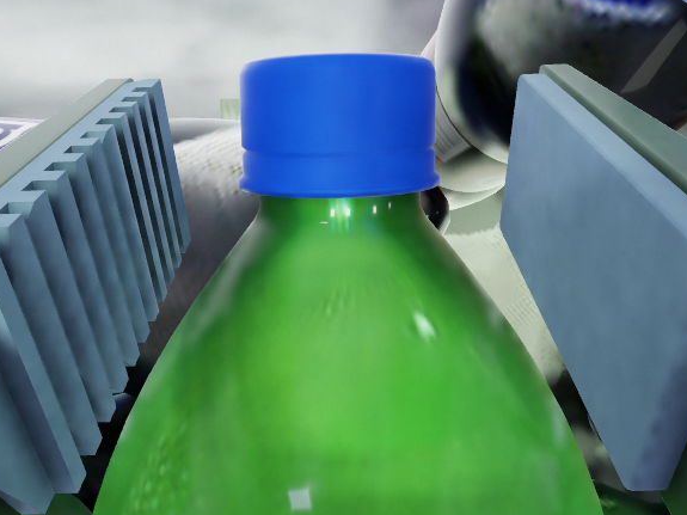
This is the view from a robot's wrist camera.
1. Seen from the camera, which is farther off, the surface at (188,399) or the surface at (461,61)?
the surface at (461,61)
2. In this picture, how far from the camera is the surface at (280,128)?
about 0.077 meters
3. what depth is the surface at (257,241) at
about 0.085 meters
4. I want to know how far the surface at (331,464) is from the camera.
about 0.069 meters
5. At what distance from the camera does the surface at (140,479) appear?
about 0.079 meters
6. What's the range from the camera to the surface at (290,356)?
about 0.074 meters
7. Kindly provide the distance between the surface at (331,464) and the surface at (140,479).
about 0.029 meters
